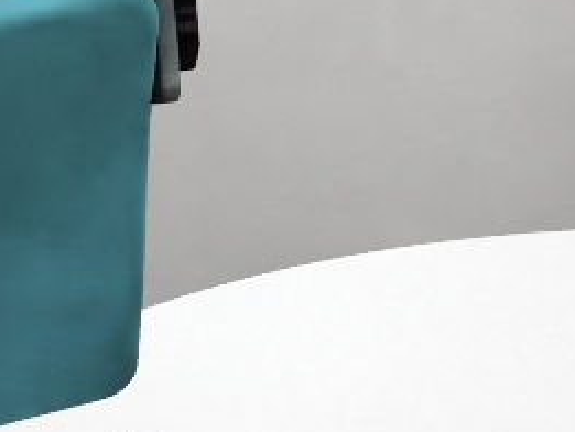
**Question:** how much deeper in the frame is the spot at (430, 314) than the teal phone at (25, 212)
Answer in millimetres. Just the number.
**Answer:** 382

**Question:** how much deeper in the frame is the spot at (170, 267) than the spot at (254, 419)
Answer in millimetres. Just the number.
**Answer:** 521

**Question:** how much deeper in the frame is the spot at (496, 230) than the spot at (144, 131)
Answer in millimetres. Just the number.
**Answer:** 785

